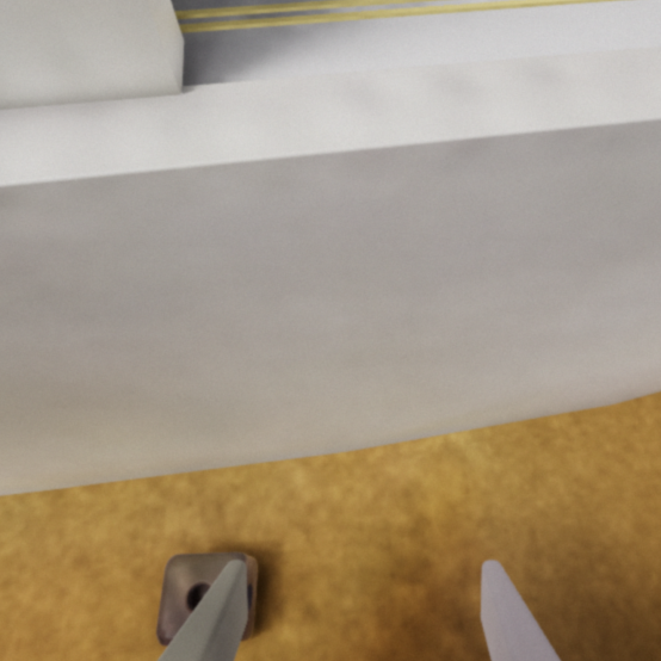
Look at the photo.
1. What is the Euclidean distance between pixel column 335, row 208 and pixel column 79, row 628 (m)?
My estimate is 0.275 metres.
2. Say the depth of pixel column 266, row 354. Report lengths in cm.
17.1 centimetres.
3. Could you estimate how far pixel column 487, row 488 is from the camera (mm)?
298 millimetres, roughly.
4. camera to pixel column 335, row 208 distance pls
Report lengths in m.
0.105 metres.
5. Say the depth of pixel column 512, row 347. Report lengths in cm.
It's roughly 19.0 centimetres from the lens.
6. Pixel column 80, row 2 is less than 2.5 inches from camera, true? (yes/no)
No.
